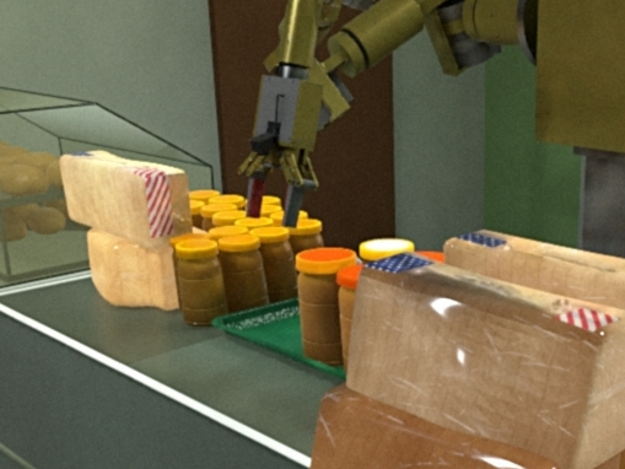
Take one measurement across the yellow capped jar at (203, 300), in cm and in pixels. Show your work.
Physical span: about 9.7 cm
Edges: (199, 259), (206, 327)
Apparent span = sqrt((206 - 199)^2 + (327 - 259)^2) = 68 px
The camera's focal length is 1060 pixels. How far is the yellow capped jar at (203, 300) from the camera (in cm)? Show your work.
Depth = focal length * physical span / apparent span = 1060 * 9.7 / 68 = 151.2 cm
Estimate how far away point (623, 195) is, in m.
1.663
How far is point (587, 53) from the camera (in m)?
1.625
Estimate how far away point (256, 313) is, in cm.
150.5
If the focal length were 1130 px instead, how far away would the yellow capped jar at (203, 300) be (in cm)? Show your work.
Depth = focal length * physical span / apparent span = 1130 * 9.7 / 68 = 161.2 cm
